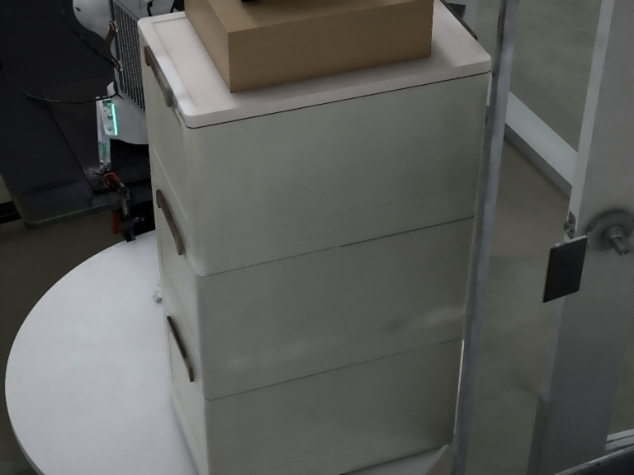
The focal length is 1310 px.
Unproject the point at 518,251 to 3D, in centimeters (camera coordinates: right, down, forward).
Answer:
(62.1, 4.2, 403.3)

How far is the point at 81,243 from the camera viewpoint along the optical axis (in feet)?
13.311

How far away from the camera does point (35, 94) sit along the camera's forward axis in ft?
10.492

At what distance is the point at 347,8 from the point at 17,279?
2328 mm

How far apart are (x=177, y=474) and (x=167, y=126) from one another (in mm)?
719

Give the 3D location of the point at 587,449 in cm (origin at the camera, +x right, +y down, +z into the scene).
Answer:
(60.9, 47.9, 294.1)

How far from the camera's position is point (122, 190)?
2813 mm

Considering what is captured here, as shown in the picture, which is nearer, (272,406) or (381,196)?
(381,196)

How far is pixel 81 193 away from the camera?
113.42 inches

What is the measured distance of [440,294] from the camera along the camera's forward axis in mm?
2174

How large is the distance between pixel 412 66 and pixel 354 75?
0.291 ft

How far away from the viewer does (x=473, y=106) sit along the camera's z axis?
1958mm

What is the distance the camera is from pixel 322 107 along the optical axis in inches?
73.39

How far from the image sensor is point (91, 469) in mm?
2373

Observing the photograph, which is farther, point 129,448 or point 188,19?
point 129,448

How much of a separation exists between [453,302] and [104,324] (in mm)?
824

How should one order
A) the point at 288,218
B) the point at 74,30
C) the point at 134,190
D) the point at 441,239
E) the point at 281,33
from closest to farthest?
the point at 281,33 → the point at 288,218 → the point at 441,239 → the point at 74,30 → the point at 134,190

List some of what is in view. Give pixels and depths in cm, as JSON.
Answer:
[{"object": "cabinet tier", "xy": [221, 341], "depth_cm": 206.6}, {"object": "stacked white cabinet", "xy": [408, 406], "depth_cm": 231.8}]
